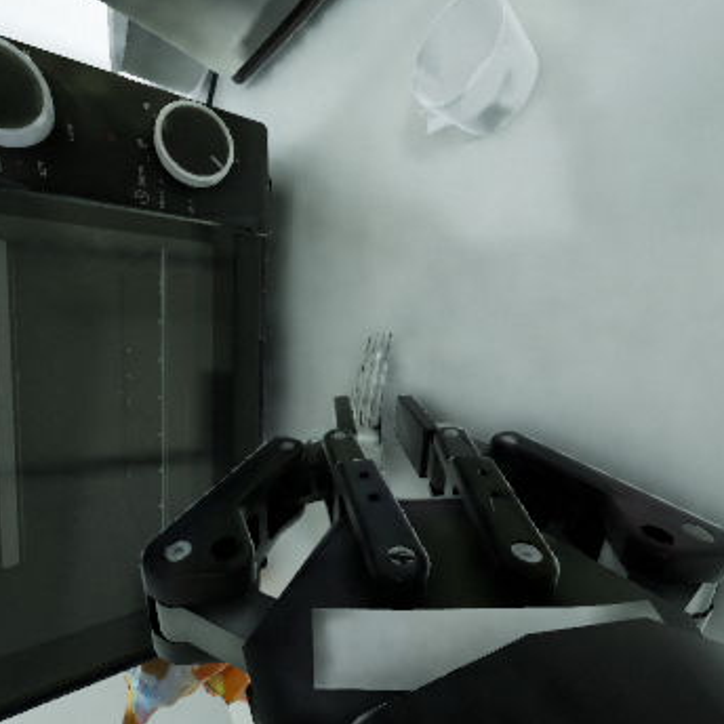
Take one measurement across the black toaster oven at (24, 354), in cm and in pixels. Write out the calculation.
Physical size ≈ 36.0 cm
Opposite edges: (10, 717), (37, 46)
Size in the image = √((37 − 10)² + (717 − 46)²) = 672 px
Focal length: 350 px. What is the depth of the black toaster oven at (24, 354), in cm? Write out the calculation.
Depth = focal length × physical size ÷ size in the image = 350 × 36.0 ÷ 672 = 18.8 cm
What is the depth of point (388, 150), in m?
0.177
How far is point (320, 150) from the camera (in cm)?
22.1
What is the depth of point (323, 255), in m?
0.223
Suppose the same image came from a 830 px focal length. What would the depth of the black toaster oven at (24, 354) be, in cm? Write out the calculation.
Depth = focal length × physical size ÷ size in the image = 830 × 36.0 ÷ 672 = 44.5 cm
